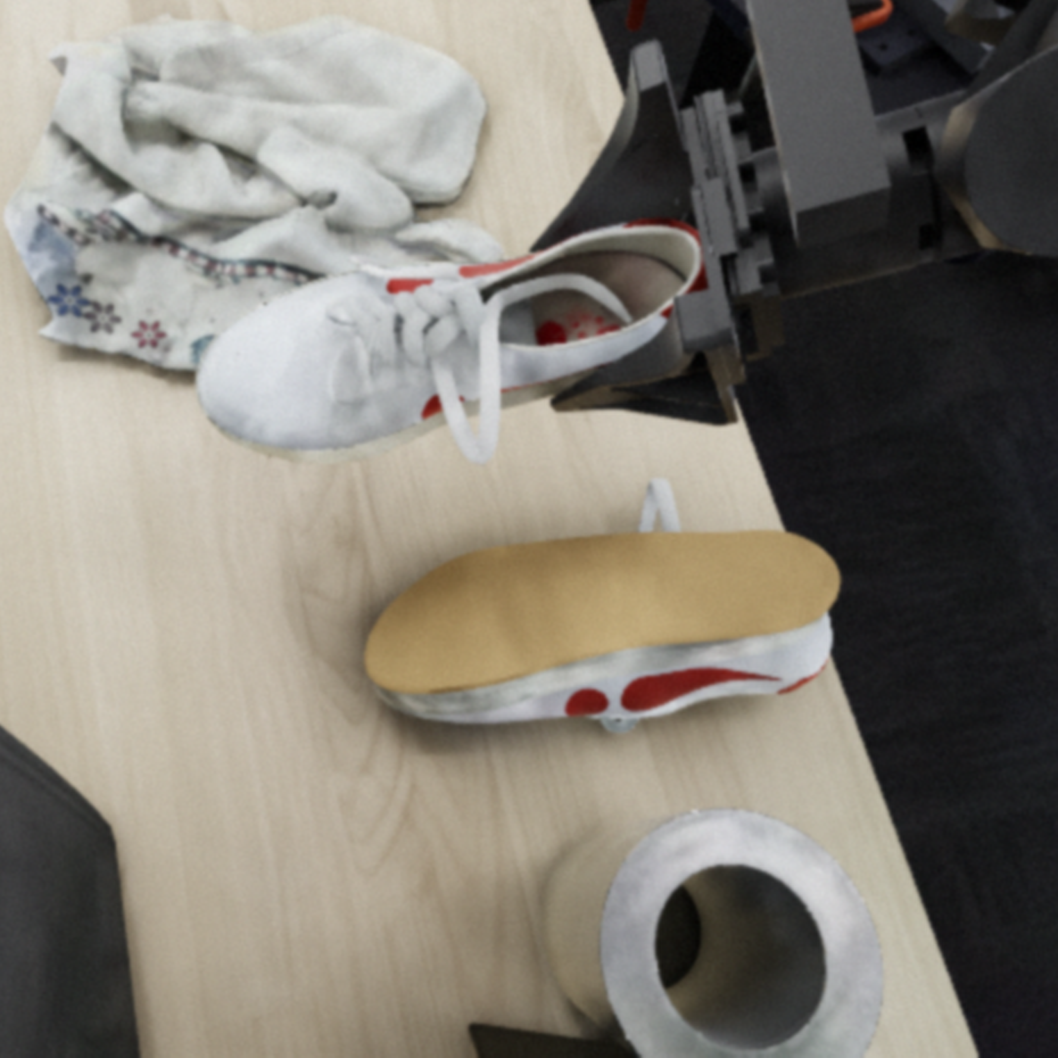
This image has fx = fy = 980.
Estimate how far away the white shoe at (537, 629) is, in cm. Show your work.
True size ≈ 23.7 cm
Endpoints: (366, 671), (832, 558)
Apparent size = sqrt((832 - 366)^2 + (671 - 558)^2) = 480 px
Depth = focal length * true size / apparent size = 980 * 23.7 / 480 = 48.4 cm
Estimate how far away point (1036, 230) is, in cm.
27.5
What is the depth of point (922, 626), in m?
1.430
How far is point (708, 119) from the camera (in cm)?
35.2
